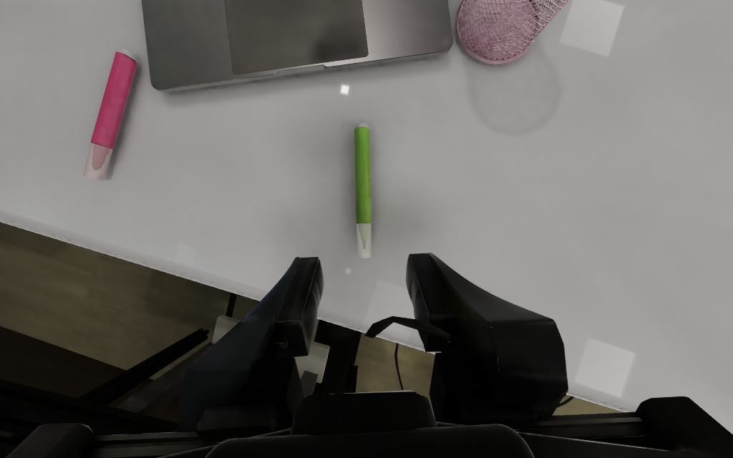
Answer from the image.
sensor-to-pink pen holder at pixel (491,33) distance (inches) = 9
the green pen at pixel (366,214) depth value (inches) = 8
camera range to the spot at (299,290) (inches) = 4
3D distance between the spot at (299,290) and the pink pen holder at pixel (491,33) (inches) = 12
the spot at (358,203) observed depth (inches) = 8
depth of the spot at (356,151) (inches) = 8
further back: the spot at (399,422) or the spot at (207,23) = spot at (207,23)
